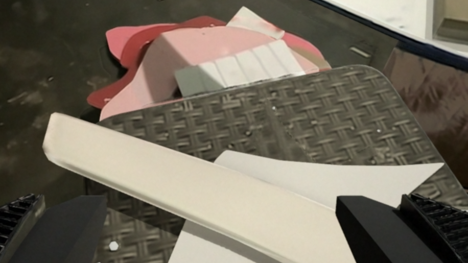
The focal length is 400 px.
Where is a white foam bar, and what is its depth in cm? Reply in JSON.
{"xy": [315, 249], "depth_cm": 27.3}
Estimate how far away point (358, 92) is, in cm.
38.9
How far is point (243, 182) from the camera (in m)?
0.304
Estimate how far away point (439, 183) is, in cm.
32.7
